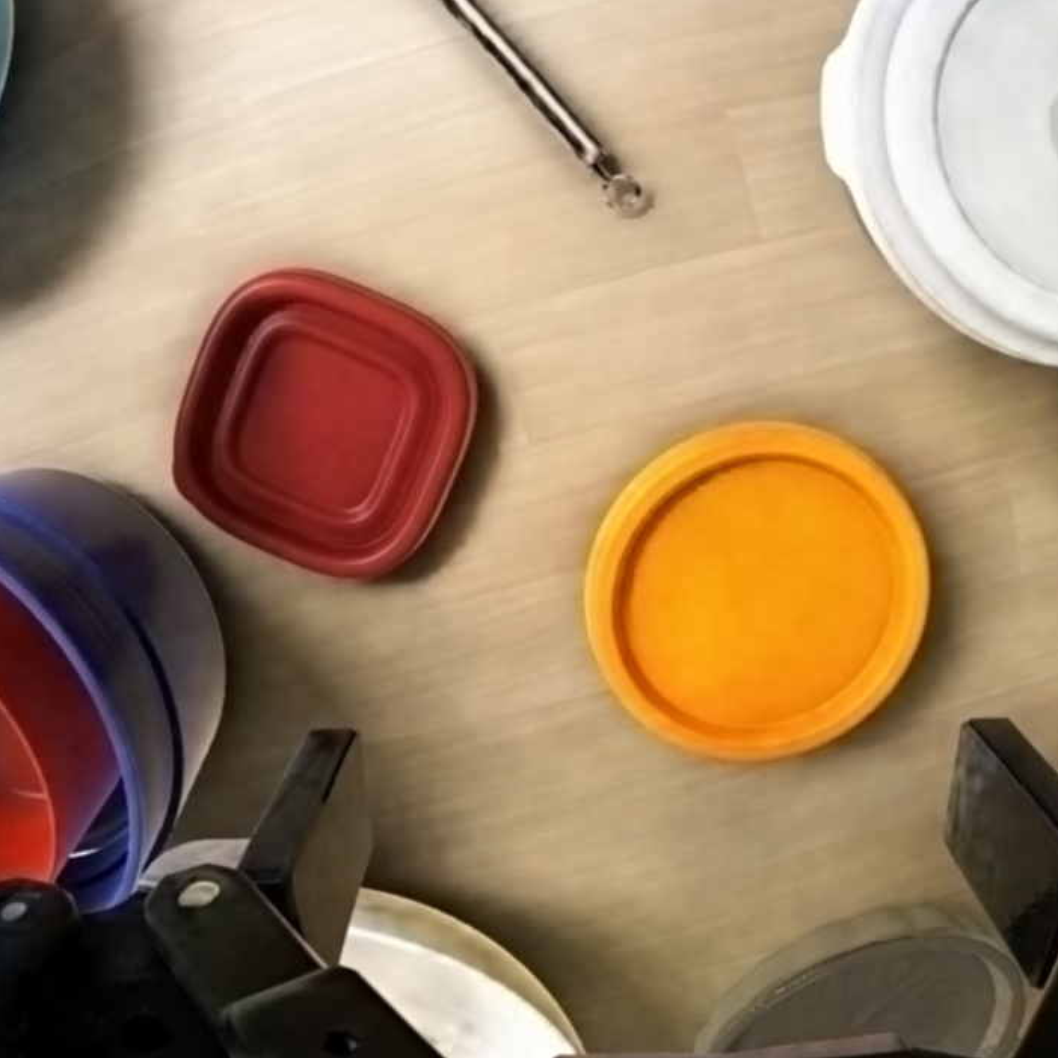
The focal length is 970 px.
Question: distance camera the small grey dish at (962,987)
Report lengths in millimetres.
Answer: Roughly 262mm.

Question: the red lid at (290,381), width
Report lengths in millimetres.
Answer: Roughly 67mm.

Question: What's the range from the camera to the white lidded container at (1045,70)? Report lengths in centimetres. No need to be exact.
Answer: Roughly 14cm.

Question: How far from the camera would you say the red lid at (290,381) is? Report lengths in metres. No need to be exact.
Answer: Roughly 0.22m.

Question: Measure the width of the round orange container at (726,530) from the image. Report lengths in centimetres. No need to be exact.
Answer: Roughly 8cm.

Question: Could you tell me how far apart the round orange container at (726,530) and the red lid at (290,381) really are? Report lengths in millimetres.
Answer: Roughly 106mm.

